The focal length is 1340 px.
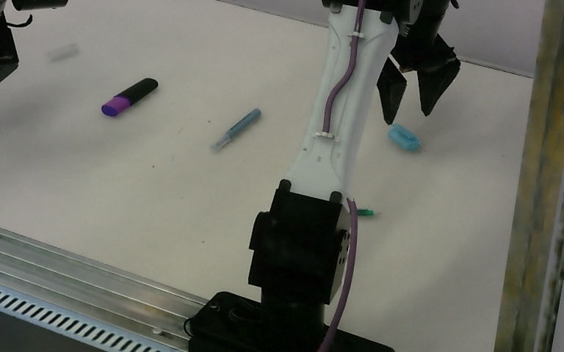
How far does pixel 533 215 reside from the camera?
79.3 centimetres

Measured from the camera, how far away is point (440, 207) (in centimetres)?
159.2

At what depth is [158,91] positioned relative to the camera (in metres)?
1.827

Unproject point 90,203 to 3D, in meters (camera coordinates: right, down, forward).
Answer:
(-0.224, 0.032, 1.569)

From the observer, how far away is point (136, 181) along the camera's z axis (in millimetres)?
1617

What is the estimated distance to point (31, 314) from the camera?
4.496 ft

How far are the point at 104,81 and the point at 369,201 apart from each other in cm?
45.8

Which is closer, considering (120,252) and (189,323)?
(189,323)

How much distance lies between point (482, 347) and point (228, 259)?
0.982ft

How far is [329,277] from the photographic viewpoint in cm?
124.9

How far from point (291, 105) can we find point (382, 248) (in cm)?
36.0

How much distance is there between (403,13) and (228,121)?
1.655 feet

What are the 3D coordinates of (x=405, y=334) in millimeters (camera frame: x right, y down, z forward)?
(126, 163, 1372)

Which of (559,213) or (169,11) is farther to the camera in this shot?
(169,11)

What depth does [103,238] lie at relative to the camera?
1.505 m

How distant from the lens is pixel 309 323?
4.168 feet

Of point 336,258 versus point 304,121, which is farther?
point 304,121
